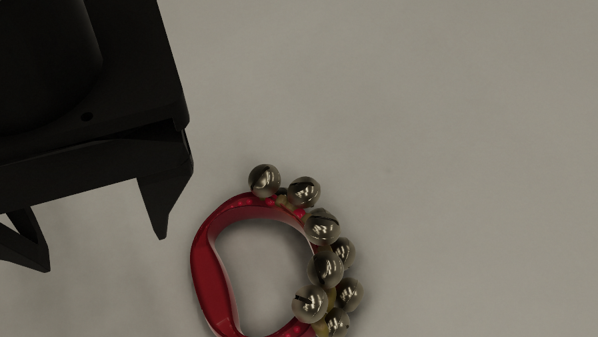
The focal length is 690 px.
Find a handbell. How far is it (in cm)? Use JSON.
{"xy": [334, 251], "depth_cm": 38.0}
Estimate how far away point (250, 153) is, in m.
0.453
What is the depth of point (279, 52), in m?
0.512
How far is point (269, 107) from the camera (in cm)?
47.8
